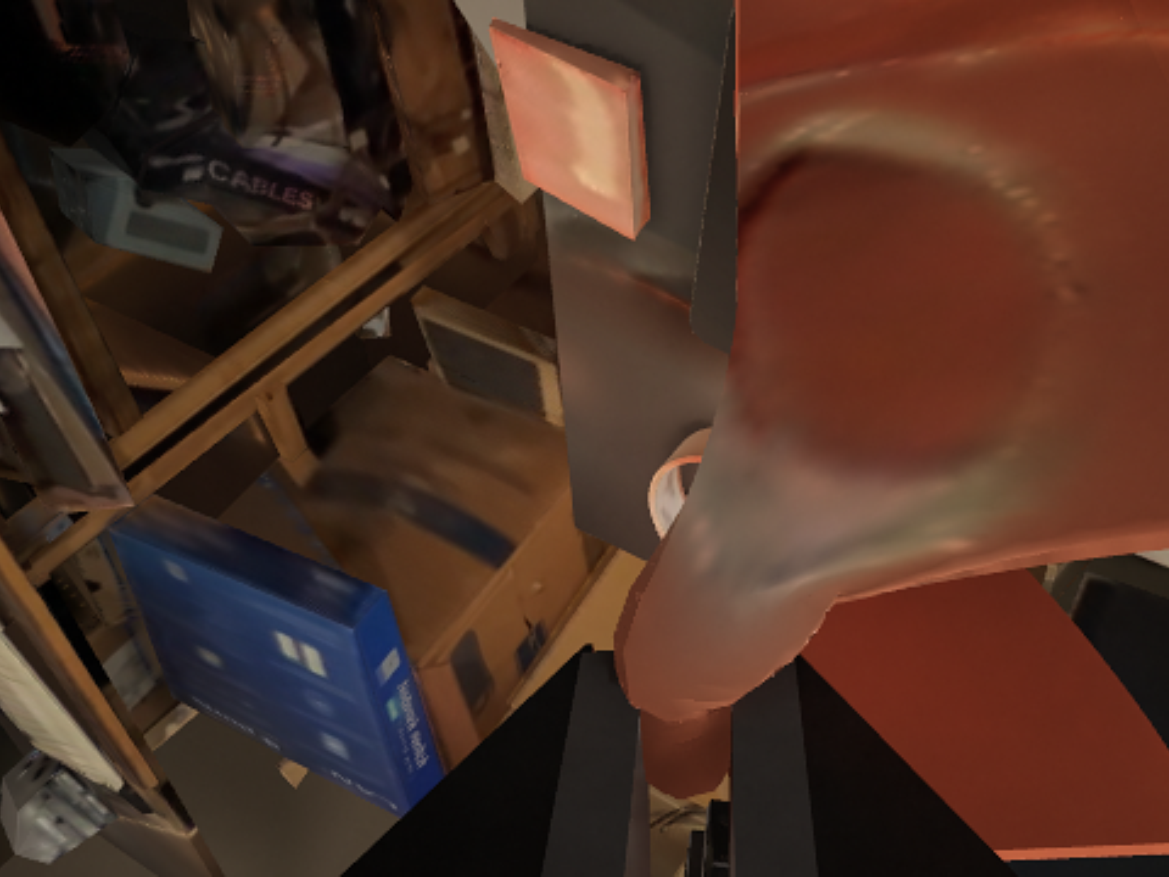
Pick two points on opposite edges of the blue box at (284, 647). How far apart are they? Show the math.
Physical size ≈ 39.8 cm
Endpoints: (119, 559), (428, 723)
Size in pixels = sqrt((428 - 119)^2 + (723 - 559)^2) = 350 px
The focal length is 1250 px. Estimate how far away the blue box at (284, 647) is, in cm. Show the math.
Depth = focal length * physical size / size in pixels = 1250 * 39.8 / 350 = 142.1 cm
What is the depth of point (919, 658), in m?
0.180
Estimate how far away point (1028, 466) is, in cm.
12.6
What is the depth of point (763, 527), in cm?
12.5
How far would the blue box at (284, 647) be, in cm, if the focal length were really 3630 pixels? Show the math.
Depth = focal length * physical size / size in pixels = 3630 * 39.8 / 350 = 412.8 cm
